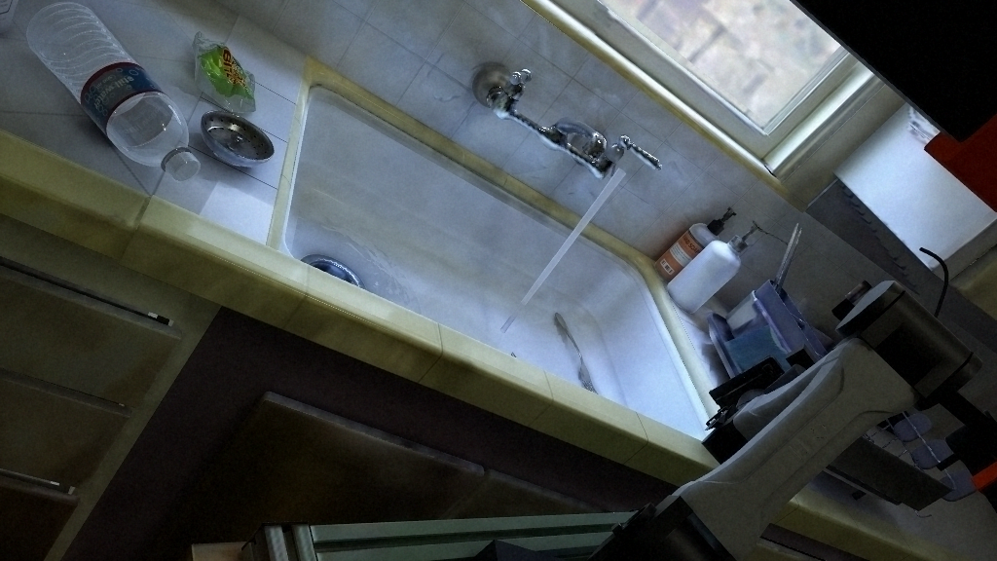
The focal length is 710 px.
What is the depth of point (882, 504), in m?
1.265
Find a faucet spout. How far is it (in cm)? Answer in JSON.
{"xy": [597, 147], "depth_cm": 98.7}
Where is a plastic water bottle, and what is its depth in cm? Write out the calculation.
Position in the image: (143, 130)
Endpoints: (41, 8), (173, 156)
Apparent size = √((173 - 41)² + (156 - 8)²) = 198 px
Physical size ≈ 18.7 cm
Distance = focal length · physical size / apparent size = 710 · 18.7 / 198 = 67.1 cm
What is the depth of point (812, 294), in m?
1.564
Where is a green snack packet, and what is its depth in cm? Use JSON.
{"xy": [240, 93], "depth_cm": 83.4}
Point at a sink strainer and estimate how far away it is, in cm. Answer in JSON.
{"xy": [223, 140], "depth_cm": 76.4}
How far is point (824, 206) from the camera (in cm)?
141.5
